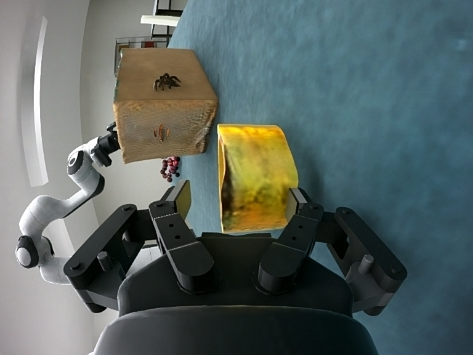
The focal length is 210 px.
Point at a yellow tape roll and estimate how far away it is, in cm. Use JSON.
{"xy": [250, 186], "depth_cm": 13.2}
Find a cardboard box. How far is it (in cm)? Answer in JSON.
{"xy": [180, 110], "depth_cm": 28.4}
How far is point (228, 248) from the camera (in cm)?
7.9
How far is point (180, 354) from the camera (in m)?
0.02
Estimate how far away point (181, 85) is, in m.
0.29
